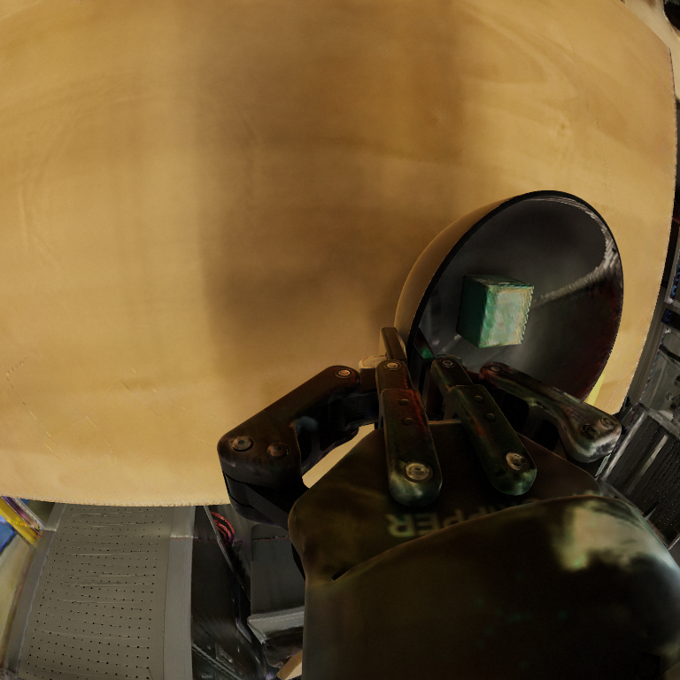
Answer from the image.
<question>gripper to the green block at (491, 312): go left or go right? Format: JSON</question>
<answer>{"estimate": "right"}</answer>
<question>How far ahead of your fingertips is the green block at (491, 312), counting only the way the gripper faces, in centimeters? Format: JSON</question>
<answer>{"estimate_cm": 2.3}</answer>
